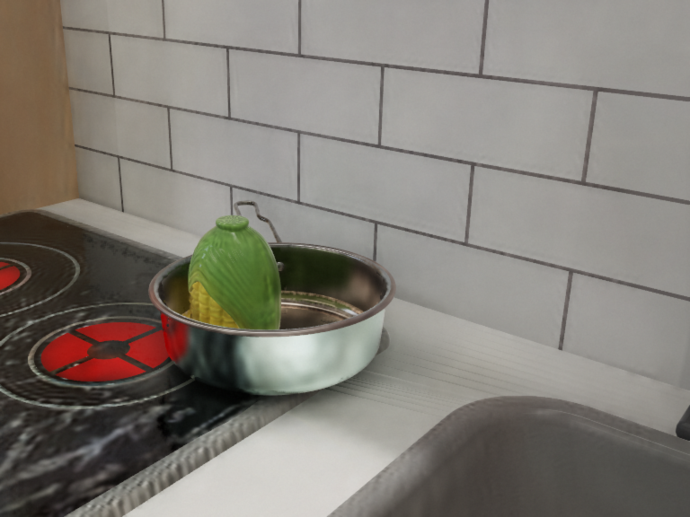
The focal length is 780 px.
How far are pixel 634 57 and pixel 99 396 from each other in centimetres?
22.9

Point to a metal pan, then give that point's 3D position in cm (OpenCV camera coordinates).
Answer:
[333, 344], at (-0.4, 3.1, 27.8)

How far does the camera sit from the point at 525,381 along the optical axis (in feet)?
1.01

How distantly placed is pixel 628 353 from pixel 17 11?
38.6 cm

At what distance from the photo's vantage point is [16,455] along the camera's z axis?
24.6 centimetres

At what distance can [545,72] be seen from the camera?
30.5cm

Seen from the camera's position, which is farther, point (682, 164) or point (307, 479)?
point (682, 164)

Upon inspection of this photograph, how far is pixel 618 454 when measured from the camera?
26.4 centimetres

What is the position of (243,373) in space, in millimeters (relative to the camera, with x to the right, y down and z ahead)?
(-36, 41, 276)

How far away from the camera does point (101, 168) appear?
0.50 m

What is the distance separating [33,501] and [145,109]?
282mm

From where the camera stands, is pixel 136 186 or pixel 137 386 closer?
pixel 137 386

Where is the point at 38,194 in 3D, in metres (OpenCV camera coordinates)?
(-0.196, -0.041, 0.499)

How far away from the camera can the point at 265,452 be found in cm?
25.8

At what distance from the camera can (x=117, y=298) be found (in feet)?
1.19

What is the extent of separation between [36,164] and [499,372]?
1.083 feet

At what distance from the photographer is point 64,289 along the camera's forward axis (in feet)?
1.21

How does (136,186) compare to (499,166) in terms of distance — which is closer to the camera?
(499,166)
